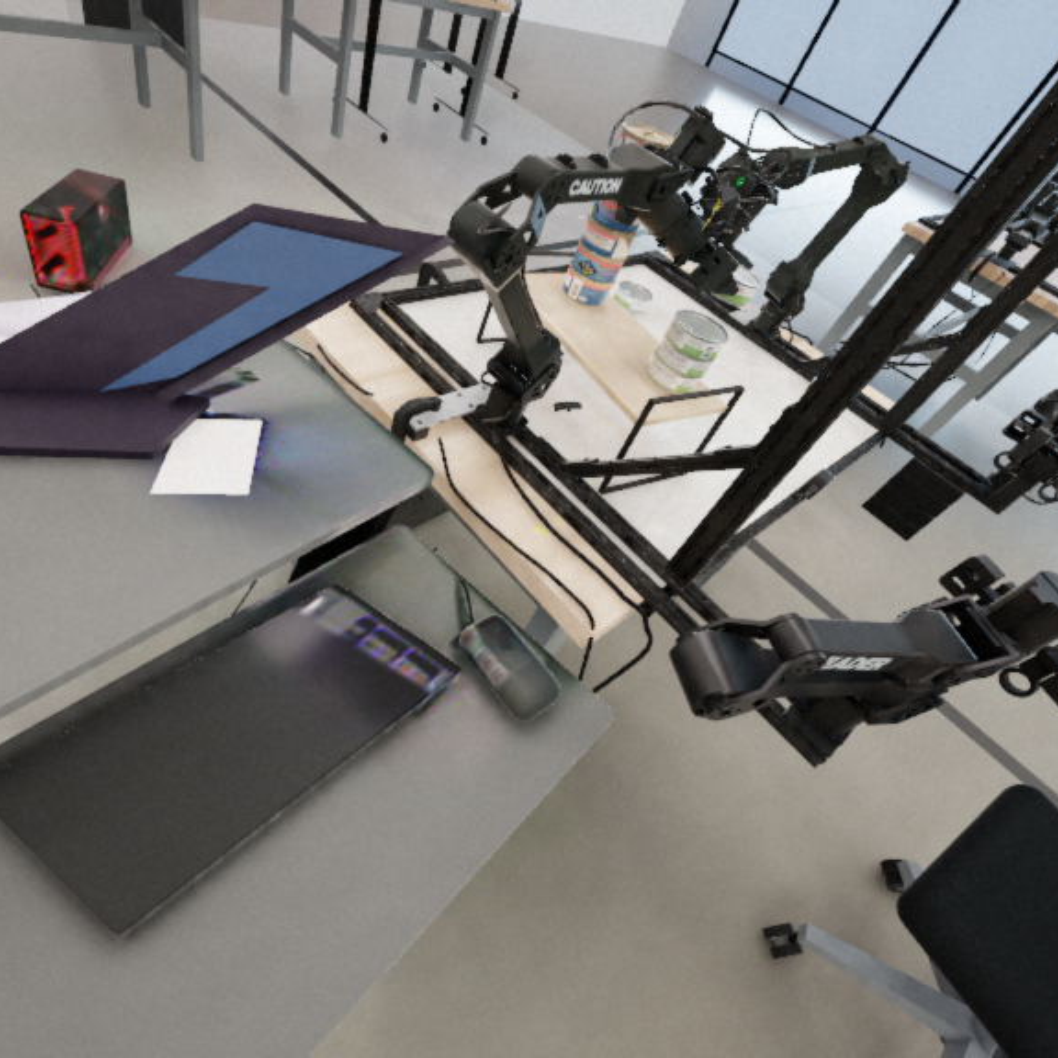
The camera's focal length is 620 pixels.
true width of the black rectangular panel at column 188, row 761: 15.7 centimetres
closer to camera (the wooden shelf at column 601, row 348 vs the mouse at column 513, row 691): the mouse
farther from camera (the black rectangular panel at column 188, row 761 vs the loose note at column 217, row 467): the loose note
